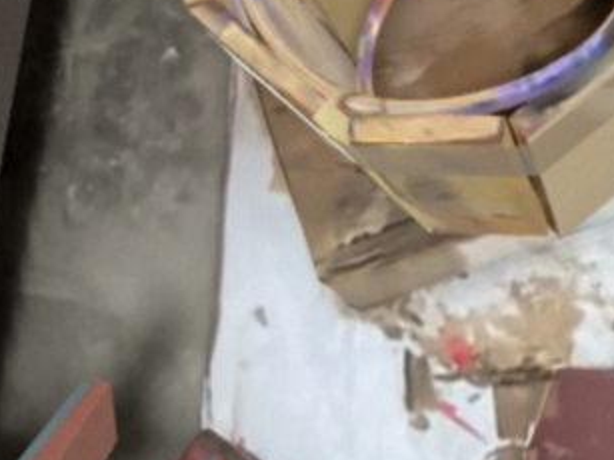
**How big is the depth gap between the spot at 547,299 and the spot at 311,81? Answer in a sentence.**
The spot at 547,299 is more remote from the camera than the spot at 311,81 by 0.263 m.

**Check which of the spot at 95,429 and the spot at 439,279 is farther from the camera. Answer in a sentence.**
Between the spot at 95,429 and the spot at 439,279, the one lying at greater depth is the spot at 439,279.

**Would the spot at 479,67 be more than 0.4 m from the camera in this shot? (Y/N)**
Y.

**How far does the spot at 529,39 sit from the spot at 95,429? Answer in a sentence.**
A straight line from the spot at 95,429 to the spot at 529,39 would be 0.401 m long.

